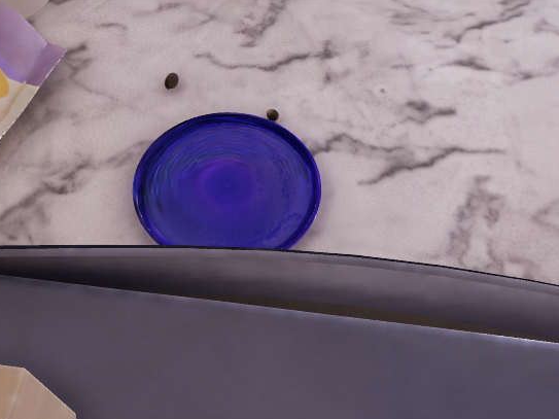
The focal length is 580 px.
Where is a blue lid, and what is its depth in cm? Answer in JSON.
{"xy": [222, 197], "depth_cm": 27.1}
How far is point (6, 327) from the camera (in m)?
0.116
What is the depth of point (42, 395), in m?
0.077
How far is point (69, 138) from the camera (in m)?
0.292
